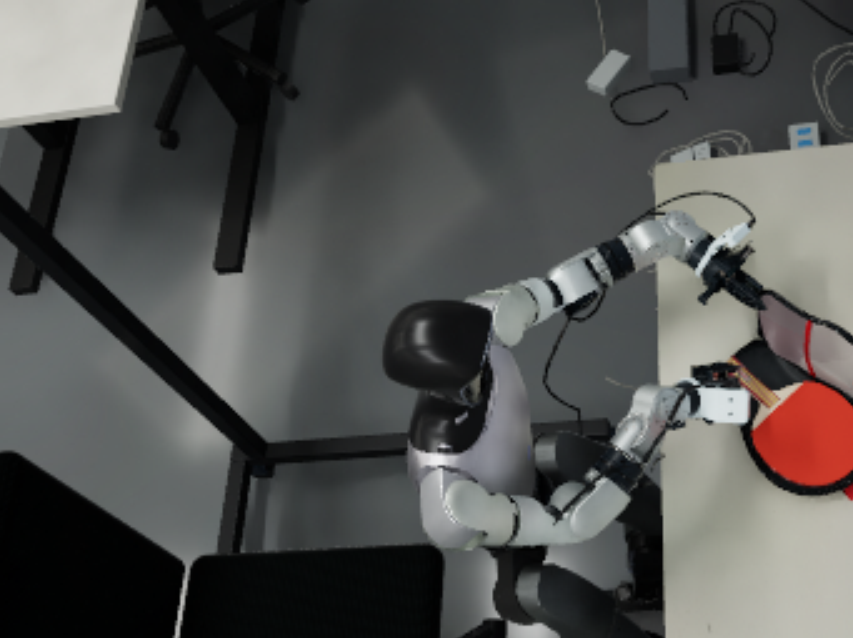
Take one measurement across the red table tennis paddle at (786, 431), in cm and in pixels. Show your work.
Actual span ≈ 14.2 cm
Endpoints: (774, 469), (803, 382)
Span in the image = √((803 − 774)² + (469 − 382)²) = 92 px
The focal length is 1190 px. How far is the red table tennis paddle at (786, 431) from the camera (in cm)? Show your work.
Distance = focal length × actual span / span in the image = 1190 × 14.2 / 92 = 183.7 cm
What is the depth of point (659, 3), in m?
3.13
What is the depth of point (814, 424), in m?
1.75
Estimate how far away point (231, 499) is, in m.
2.67
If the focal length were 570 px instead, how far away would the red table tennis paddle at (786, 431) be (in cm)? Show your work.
Distance = focal length × actual span / span in the image = 570 × 14.2 / 92 = 88.0 cm
